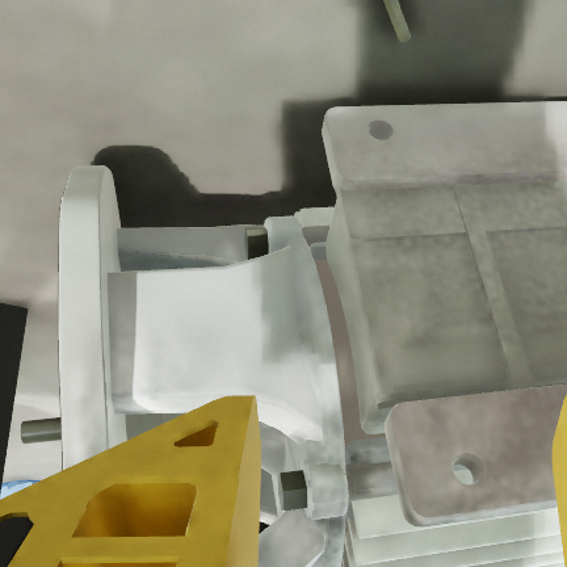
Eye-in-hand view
fingertips—point (495, 75) distance, in cm? Reply in plain English.
Answer:
Looks like 21.7 centimeters.
Robot, how far are your fingertips from point (382, 154), in cm? Reply in plain English.
Answer:
Something like 17.6 centimeters.
